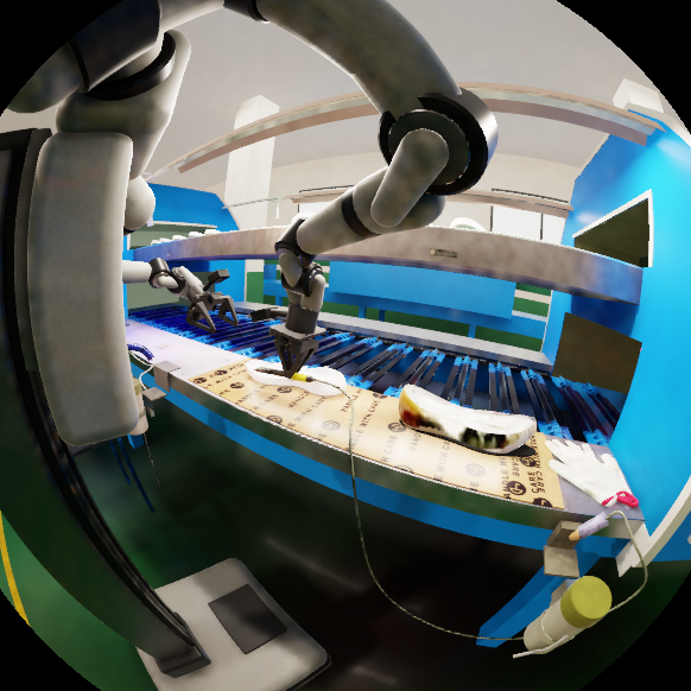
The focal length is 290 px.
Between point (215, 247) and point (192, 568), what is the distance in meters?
1.23

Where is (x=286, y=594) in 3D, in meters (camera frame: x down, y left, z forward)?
(0.907, 0.210, 0.744)

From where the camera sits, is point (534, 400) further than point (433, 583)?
No

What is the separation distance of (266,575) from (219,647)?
1.451 feet

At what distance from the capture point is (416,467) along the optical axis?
38.3 centimetres

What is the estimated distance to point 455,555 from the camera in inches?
37.07

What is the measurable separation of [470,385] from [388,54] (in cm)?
86.9

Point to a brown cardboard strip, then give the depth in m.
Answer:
(517, 481), 0.340 m

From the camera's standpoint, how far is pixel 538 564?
2.627 ft

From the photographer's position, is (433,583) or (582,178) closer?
(582,178)

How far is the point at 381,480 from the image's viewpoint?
395 millimetres

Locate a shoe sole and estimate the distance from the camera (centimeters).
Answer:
[493,426], 44.1 centimeters

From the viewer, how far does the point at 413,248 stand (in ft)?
1.92

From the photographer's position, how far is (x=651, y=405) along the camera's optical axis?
0.28 metres

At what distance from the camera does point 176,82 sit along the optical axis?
0.472 ft

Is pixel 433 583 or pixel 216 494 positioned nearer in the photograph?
pixel 433 583

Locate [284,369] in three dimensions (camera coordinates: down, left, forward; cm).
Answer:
(4.7, 11.8, 54.0)

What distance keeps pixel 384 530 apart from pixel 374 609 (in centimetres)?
41.7

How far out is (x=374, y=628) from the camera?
62.5cm

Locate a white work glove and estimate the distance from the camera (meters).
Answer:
(607, 483), 0.292 meters
